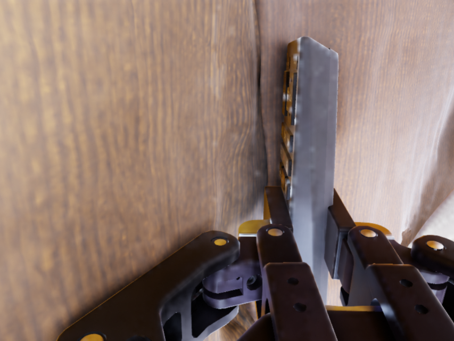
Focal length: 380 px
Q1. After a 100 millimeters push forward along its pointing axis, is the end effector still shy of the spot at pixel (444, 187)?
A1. yep

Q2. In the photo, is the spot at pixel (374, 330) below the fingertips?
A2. yep

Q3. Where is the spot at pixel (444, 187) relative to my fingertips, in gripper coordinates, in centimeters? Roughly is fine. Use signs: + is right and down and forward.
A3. [16, 6, 17]

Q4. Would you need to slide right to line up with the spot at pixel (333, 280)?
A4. yep

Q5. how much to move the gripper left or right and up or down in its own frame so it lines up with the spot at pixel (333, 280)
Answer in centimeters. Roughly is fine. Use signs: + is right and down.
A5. [3, 6]

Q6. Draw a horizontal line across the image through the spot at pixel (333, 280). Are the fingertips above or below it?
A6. above

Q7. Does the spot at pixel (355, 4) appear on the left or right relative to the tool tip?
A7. right

